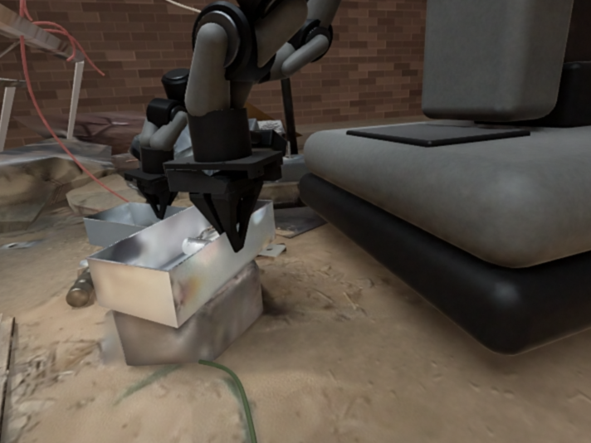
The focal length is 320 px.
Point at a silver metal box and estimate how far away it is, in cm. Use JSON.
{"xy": [183, 256], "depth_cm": 39.0}
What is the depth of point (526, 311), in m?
0.23
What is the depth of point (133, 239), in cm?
33.4
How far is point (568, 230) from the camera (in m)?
0.23
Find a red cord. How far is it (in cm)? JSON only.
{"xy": [23, 51], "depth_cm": 56.0}
